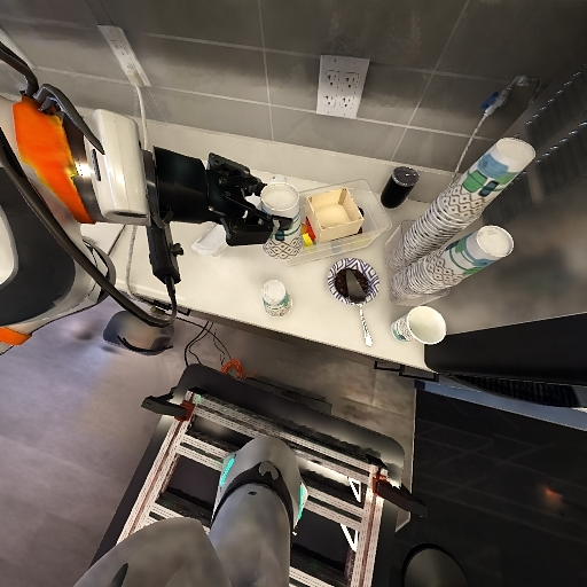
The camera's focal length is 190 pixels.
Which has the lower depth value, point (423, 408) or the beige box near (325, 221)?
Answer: beige box near (325, 221)
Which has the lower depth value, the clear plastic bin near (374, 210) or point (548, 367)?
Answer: point (548, 367)
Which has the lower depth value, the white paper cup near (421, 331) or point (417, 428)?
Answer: white paper cup near (421, 331)
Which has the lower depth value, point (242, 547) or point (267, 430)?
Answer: point (242, 547)
